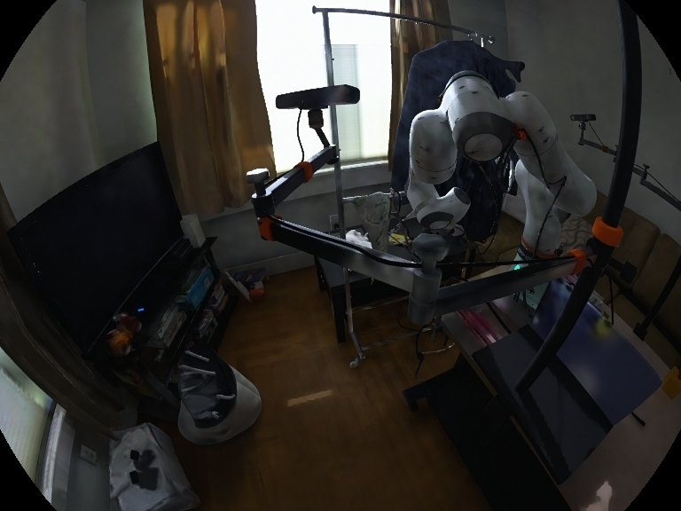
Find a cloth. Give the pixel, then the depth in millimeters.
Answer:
(376,208), 1055 millimeters

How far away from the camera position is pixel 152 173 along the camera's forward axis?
1127 millimetres

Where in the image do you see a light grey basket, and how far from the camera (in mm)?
(221, 393), 873 mm

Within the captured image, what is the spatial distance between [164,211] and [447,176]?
1.439m

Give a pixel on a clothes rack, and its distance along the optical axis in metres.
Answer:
(324, 11), 0.625 metres

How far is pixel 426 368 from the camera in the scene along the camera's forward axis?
129.7 cm

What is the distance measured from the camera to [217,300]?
163.4cm

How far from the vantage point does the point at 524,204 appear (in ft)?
5.012

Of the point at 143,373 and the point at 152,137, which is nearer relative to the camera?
the point at 143,373

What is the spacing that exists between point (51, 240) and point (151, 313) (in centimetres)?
59.2

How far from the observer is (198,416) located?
2.553ft

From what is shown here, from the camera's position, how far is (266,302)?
6.063ft

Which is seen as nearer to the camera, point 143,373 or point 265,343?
point 143,373

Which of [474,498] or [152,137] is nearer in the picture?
[474,498]

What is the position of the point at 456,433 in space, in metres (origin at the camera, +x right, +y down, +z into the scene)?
(0.488, 0.749, 0.858)

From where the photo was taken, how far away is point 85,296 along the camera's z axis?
72.6 centimetres

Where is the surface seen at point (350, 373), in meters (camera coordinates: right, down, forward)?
(0.055, 0.639, 1.324)

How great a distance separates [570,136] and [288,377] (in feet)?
8.867

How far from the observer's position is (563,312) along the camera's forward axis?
29.3 cm

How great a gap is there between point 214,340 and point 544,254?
1.772m
